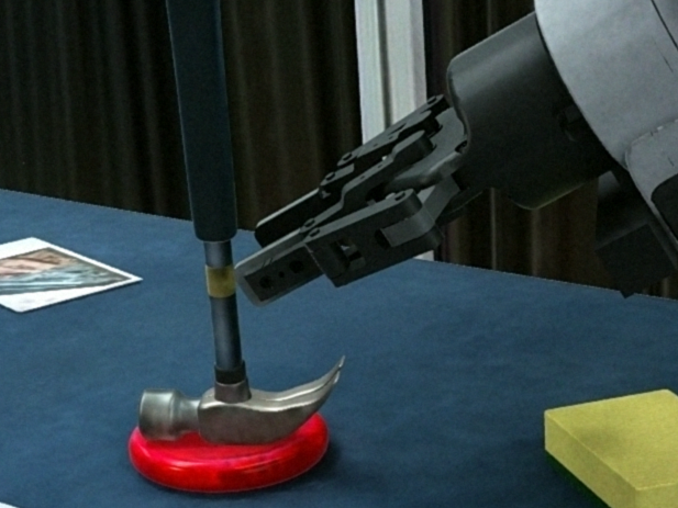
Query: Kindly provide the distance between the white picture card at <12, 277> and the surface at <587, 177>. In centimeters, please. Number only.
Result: 52.5
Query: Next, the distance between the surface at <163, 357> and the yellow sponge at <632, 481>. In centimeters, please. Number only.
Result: 34.1
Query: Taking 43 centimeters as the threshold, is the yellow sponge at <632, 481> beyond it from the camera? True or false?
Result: True
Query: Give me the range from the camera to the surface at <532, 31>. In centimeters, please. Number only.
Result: 74.1
